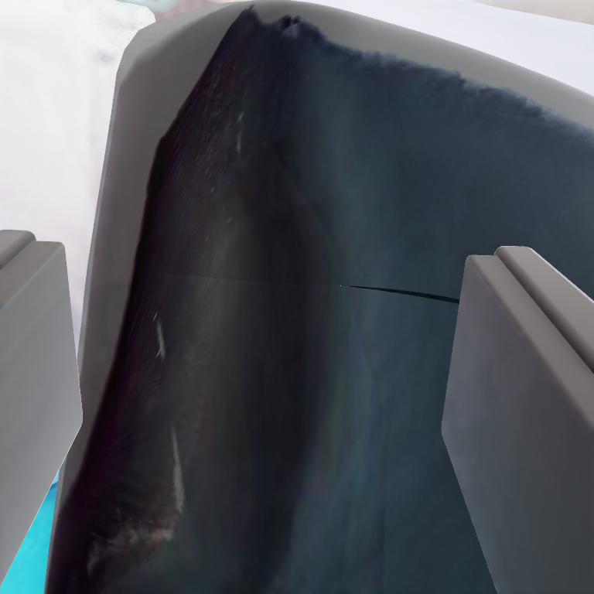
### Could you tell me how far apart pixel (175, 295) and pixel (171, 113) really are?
~0.066 meters.

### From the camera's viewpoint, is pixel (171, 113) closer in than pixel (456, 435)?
No.

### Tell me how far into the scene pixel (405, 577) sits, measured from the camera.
~0.149 meters.

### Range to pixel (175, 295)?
~0.153 meters.

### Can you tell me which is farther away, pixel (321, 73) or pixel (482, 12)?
Pixel (482, 12).

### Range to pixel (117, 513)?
~0.134 meters.

